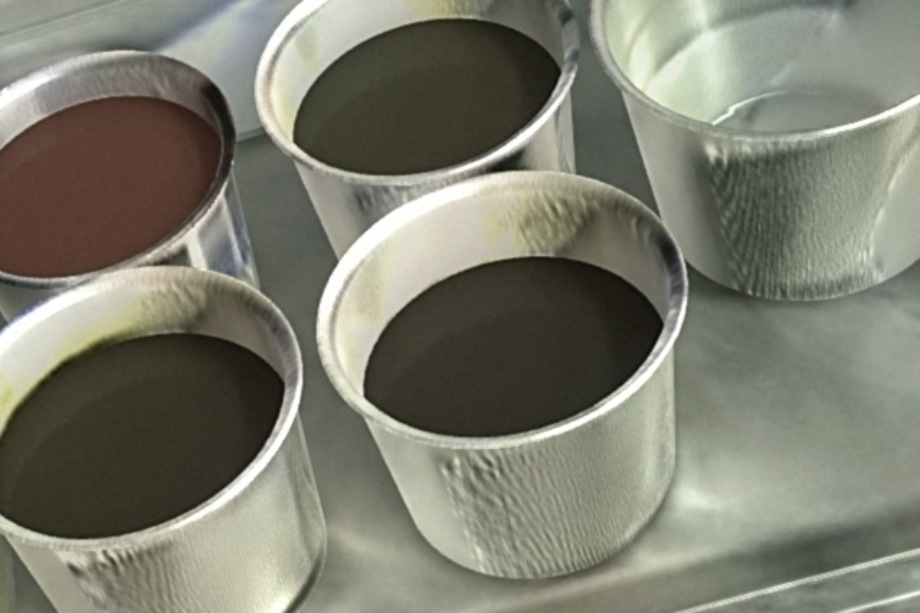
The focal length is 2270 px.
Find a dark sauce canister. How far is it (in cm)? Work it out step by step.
Pixel: (78, 416)
Endpoints: (31, 572), (299, 347)
Size in pixels = √((299 - 31)² + (572 - 347)²) = 350 px
True size ≈ 15.0 cm
Depth = focal length · true size / size in pixels = 2270 · 15.0 / 350 = 97.3 cm
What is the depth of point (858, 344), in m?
1.047
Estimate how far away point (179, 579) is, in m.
0.955
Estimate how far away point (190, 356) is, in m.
1.023
